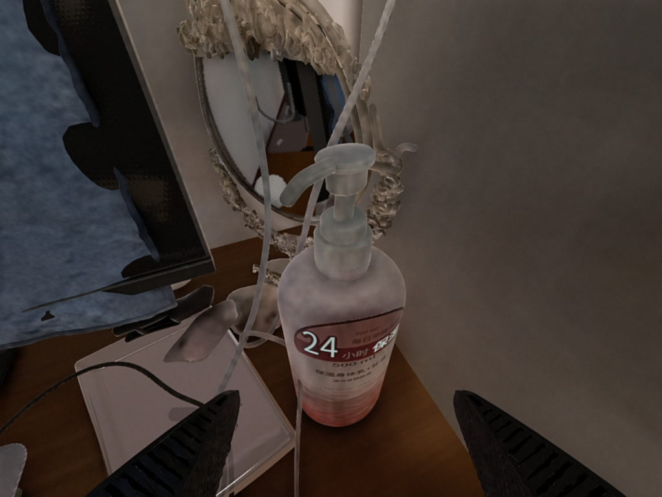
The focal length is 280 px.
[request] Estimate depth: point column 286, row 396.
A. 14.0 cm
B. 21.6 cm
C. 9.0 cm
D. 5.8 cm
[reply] B
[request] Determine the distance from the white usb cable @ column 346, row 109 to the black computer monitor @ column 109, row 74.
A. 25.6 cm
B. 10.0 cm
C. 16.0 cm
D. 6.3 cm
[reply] B
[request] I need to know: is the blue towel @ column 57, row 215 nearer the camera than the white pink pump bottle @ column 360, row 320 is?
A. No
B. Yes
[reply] A
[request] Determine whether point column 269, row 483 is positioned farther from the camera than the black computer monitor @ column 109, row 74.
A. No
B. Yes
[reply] B
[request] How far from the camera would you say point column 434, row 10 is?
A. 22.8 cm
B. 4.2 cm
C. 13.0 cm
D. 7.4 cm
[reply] C
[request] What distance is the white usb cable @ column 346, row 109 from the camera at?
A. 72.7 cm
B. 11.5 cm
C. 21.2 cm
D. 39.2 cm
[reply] B
